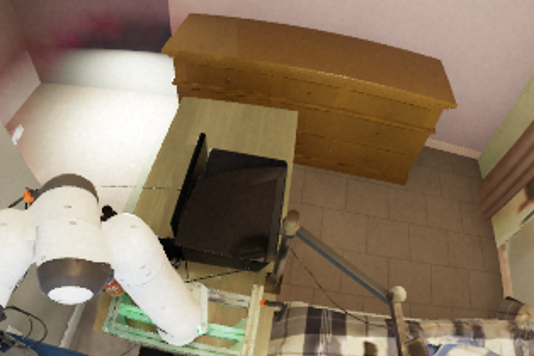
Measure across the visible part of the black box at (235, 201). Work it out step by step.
Real span: about 44.0 cm
Opposite edges: (214, 265), (251, 155)
Apparent span = sqrt((251 - 214)^2 + (265 - 155)^2) = 116 px
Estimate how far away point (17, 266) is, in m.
0.45
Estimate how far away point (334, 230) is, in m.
2.26
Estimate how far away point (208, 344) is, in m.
1.06
